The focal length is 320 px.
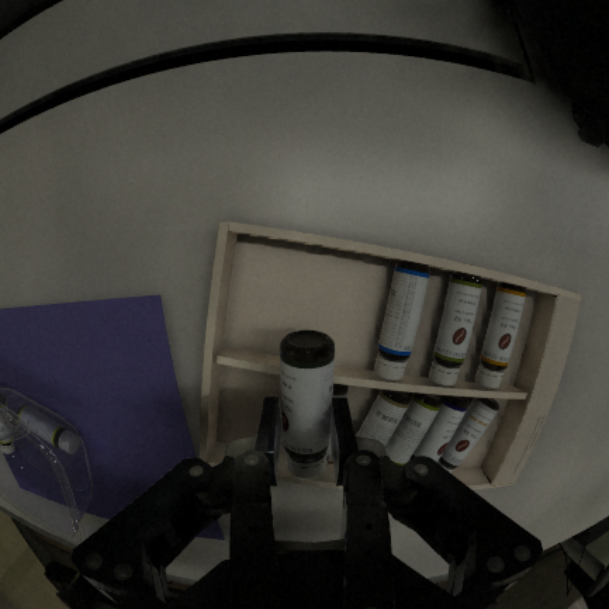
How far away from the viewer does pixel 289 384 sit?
0.427 feet

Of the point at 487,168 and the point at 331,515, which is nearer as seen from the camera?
the point at 487,168

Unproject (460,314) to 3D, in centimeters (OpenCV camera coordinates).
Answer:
(10.3, 0.7, 19.3)

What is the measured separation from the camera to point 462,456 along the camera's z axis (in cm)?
21.2

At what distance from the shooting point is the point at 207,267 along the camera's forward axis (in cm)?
21.7

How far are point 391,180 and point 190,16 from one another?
0.225 metres

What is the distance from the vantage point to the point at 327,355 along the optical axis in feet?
0.412

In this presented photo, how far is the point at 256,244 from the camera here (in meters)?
0.211

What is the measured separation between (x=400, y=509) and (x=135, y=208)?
24.7 centimetres

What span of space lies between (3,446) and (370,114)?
0.513m

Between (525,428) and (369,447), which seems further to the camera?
(525,428)

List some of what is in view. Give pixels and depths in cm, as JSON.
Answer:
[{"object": "clear plastic box", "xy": [35, 494], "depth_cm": 23.5}, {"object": "bottle", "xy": [310, 394], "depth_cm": 12.9}]

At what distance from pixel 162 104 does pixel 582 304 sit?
0.402 m

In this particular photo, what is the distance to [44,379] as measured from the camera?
235mm

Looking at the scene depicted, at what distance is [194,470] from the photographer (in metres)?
0.091

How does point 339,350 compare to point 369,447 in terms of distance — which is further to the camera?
point 339,350

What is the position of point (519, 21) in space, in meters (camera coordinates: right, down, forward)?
(0.214, -0.272, 0.168)

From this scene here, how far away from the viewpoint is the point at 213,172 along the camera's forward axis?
20.5cm
